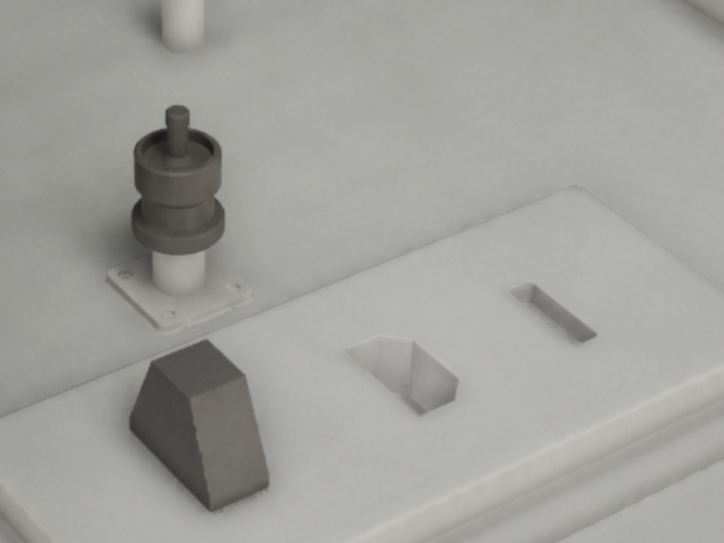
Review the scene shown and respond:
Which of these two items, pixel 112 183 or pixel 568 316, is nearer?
pixel 568 316

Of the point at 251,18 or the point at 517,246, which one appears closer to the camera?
the point at 517,246

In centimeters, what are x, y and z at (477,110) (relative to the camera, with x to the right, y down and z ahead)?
(2.1, -2.9, 44.1)

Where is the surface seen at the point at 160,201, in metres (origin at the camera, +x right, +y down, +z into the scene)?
(-0.031, -0.011, 0.376)

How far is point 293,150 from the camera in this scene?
42.8cm

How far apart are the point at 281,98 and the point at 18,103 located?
0.05m

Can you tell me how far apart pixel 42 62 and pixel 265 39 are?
0.04 meters

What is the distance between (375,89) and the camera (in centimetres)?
44.5

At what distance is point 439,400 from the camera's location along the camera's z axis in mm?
372

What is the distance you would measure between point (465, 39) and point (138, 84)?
0.206 feet

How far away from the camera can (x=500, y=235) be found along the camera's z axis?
1.298 ft

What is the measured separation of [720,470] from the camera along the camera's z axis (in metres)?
0.35

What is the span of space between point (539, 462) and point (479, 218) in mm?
70

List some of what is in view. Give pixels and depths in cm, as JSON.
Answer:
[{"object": "dark stepped cylinder", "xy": [192, 169], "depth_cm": 37.4}, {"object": "dark grey tapered block", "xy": [209, 420], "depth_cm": 33.5}]

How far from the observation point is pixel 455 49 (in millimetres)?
457

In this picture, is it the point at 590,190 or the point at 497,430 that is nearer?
the point at 497,430

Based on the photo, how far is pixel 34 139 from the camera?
42.7cm

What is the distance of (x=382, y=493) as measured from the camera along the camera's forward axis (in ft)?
1.13
